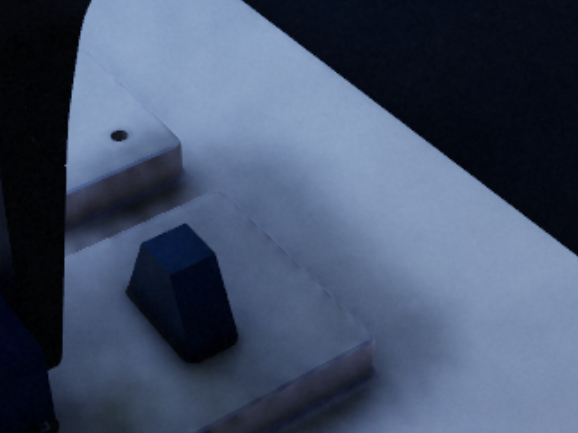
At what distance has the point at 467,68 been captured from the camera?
313mm

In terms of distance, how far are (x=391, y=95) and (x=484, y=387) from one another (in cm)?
9.5

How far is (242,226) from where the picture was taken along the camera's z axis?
0.811 feet

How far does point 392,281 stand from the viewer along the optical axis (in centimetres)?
24.9

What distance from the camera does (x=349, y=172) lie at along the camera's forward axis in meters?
0.27

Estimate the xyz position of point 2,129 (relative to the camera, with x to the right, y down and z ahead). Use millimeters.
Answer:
(-42, -13, 185)

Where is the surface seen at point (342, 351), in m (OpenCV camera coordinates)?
(0.009, 0.023, 0.224)

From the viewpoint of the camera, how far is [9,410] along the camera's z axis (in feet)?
0.66

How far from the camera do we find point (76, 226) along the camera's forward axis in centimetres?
25.9

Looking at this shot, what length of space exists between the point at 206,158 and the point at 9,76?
0.10m

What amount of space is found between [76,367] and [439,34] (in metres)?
0.15

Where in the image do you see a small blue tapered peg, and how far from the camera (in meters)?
(192, 303), 0.218 meters

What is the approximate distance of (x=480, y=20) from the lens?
32.9 centimetres

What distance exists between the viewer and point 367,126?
0.28m
